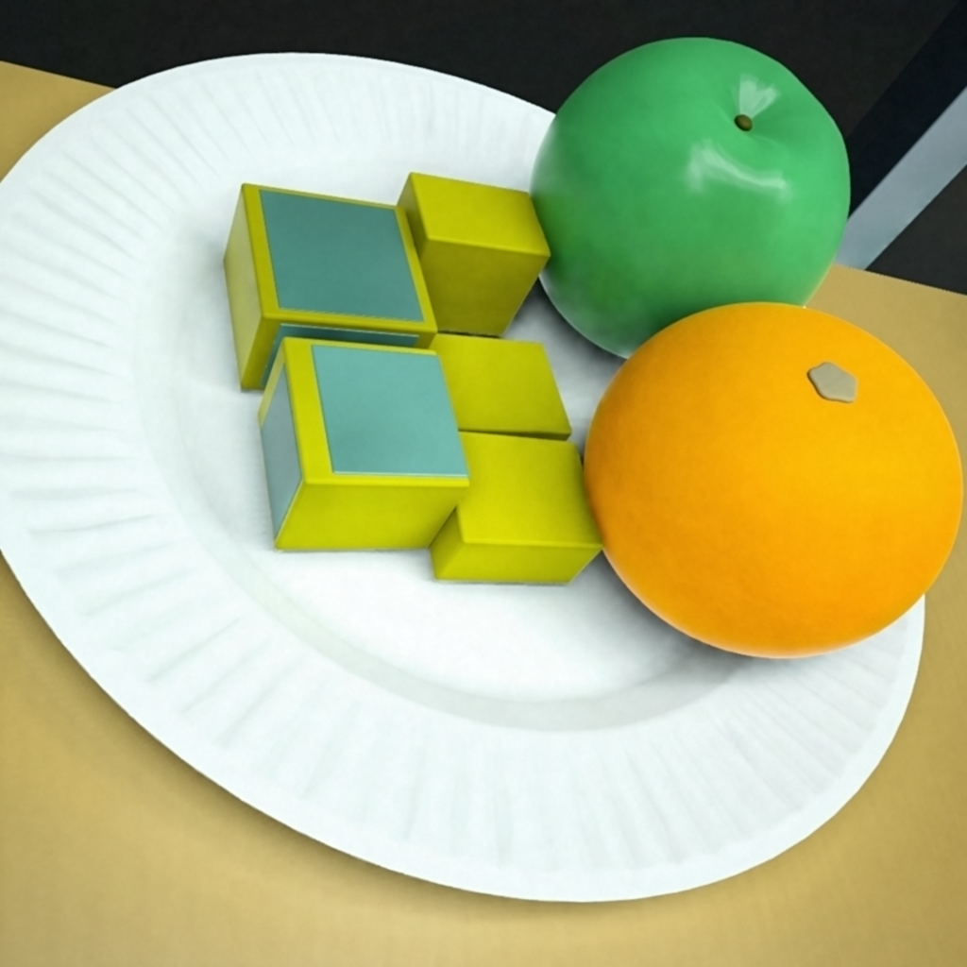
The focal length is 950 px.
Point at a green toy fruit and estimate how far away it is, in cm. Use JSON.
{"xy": [742, 173], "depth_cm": 20.0}
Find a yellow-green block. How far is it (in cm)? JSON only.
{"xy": [342, 409], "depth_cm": 17.7}
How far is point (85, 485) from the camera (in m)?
0.165
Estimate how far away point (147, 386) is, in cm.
18.8
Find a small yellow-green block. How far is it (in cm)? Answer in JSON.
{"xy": [474, 286], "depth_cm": 22.5}
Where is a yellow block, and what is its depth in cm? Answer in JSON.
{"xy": [509, 530], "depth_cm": 18.8}
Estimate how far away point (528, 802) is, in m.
0.163
